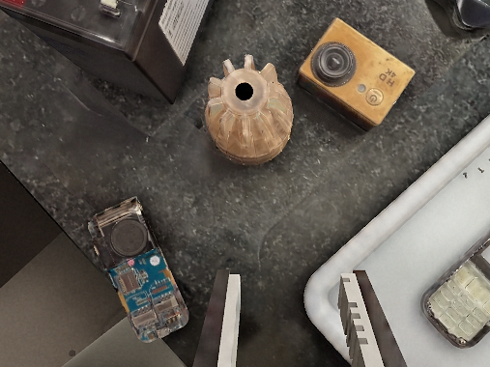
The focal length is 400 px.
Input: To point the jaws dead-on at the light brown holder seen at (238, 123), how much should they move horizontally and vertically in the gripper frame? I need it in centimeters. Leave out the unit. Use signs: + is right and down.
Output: -2.2, -1.8
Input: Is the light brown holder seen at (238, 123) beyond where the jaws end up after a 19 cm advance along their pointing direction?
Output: No
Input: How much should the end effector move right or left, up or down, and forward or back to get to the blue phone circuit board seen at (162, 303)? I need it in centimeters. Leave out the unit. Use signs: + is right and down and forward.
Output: -7.5, 10.3, 10.5
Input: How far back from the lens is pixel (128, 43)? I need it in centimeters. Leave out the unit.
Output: 17.6
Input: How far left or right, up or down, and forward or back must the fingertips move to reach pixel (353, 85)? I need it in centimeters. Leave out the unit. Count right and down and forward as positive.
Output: 4.6, -2.7, 15.6
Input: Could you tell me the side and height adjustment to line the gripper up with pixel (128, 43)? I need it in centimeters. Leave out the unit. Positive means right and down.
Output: -6.8, -5.8
